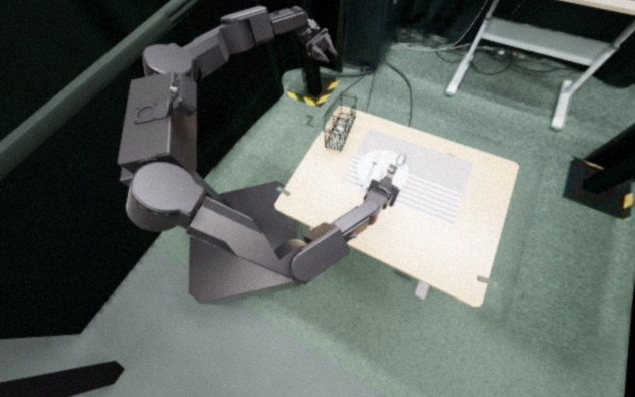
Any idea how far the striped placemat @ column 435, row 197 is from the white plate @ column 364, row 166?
30.0 centimeters.

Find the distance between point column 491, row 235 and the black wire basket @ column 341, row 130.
70.8 centimeters.

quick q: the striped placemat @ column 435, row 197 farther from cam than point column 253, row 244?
Yes.

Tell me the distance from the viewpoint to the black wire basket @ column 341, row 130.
112.6 centimeters.

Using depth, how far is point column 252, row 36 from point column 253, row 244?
81.0 centimeters.

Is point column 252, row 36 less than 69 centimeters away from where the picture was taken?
No.

